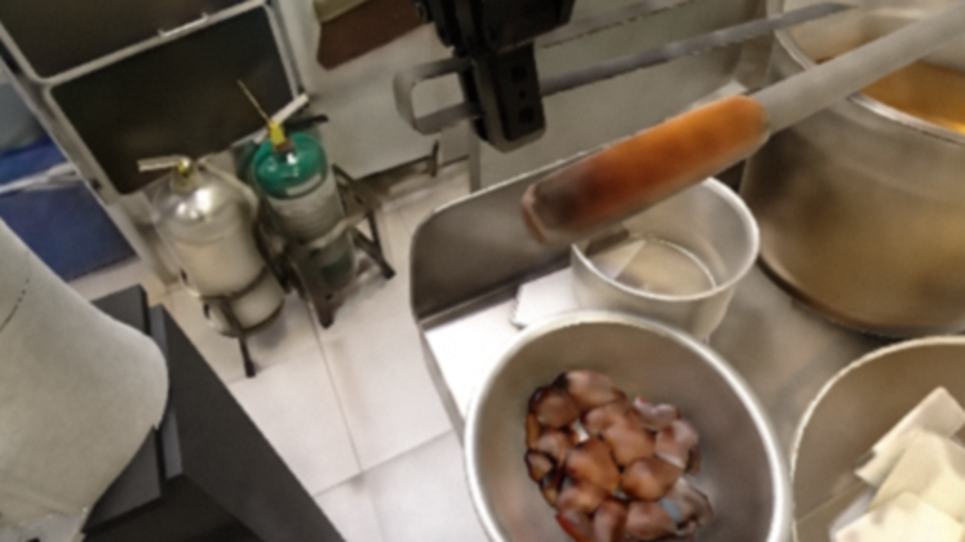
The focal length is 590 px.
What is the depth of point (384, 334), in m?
1.346
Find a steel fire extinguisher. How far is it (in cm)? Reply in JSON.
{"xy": [205, 207], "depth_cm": 104.4}
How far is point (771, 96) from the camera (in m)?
0.286
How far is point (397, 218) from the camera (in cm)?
158.0
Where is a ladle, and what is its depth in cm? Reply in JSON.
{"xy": [662, 155], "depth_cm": 25.6}
